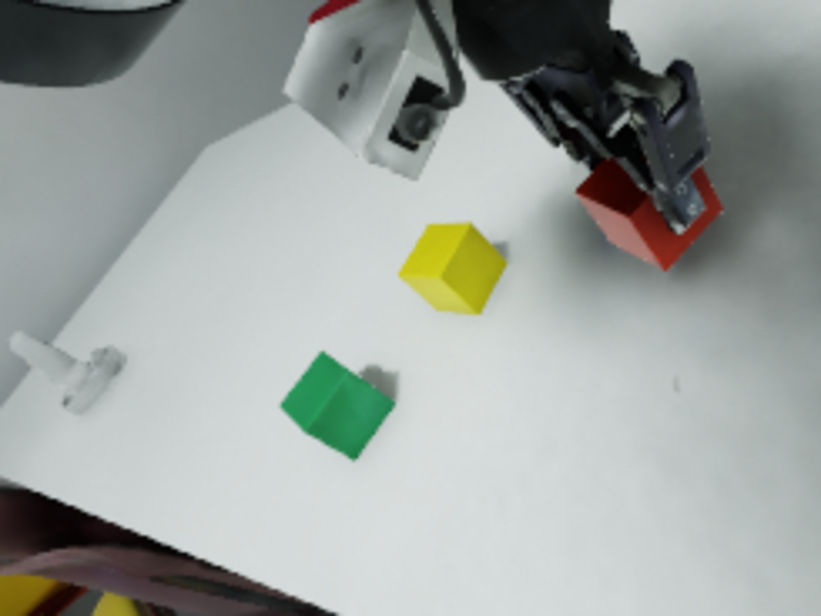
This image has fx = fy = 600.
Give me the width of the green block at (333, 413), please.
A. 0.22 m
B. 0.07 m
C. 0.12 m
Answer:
B. 0.07 m
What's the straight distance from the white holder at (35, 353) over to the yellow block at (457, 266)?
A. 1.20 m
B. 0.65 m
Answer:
B. 0.65 m
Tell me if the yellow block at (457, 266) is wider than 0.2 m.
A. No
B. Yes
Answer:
A. No
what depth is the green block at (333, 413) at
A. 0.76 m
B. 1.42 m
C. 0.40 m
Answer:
C. 0.40 m
